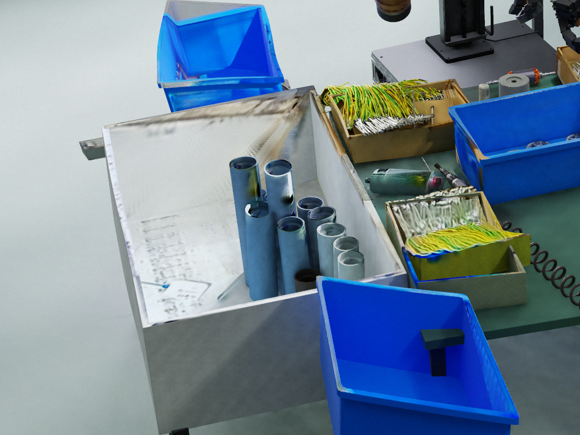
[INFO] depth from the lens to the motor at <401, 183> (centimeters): 454
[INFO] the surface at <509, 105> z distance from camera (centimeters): 471
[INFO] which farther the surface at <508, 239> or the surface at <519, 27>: surface at <519, 27>
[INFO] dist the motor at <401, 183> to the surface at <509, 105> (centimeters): 41
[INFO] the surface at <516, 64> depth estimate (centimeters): 563
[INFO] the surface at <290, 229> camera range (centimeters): 455
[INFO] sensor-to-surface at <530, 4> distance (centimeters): 459
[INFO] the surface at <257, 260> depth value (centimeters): 459
